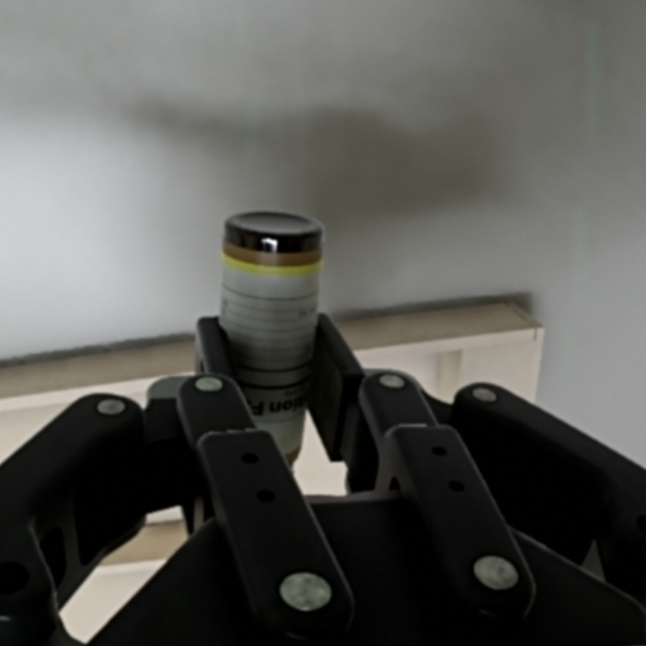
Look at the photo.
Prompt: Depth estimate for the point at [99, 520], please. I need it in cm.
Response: Approximately 12 centimetres.

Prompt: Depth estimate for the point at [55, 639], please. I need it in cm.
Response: Approximately 7 centimetres.

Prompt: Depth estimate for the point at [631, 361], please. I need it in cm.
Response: Approximately 32 centimetres.

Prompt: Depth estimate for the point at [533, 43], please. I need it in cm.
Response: Approximately 24 centimetres.

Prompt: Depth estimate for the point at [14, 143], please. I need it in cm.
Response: Approximately 21 centimetres.

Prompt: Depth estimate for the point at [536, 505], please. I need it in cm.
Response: Approximately 12 centimetres.

